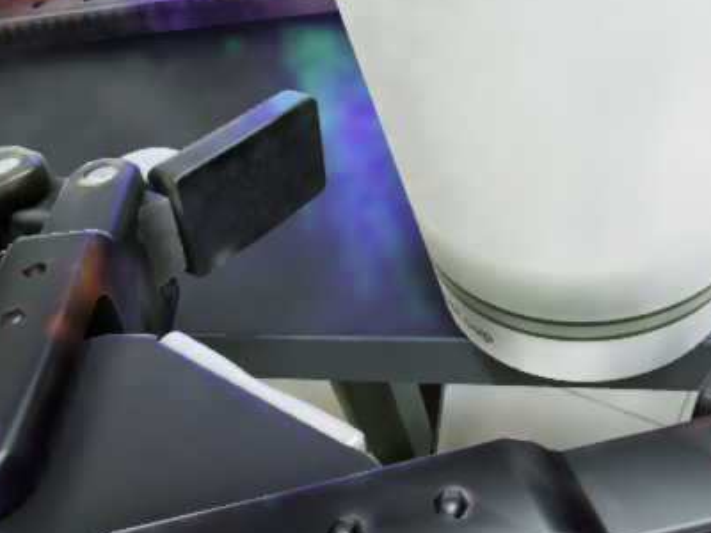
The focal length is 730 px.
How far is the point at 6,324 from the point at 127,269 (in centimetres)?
2.3

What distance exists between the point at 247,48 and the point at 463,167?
0.188m

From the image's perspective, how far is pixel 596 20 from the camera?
0.082 m

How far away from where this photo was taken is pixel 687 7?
0.081 meters

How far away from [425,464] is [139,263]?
0.066 metres

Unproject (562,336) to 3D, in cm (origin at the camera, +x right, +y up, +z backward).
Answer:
(3.9, -1.3, -13.5)

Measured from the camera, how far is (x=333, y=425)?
0.253 feet

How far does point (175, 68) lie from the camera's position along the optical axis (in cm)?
27.9

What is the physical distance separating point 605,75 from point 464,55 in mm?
17

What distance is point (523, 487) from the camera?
2.37 inches

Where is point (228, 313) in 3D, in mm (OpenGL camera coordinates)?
(-32, -12, -186)

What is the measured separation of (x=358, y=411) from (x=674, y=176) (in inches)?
25.49

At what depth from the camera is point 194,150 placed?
128 mm

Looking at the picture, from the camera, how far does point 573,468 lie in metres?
0.066

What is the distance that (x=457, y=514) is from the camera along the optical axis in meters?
0.060

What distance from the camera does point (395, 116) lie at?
0.376ft

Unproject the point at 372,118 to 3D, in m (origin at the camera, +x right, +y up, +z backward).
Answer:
(0.006, 0.046, -0.229)
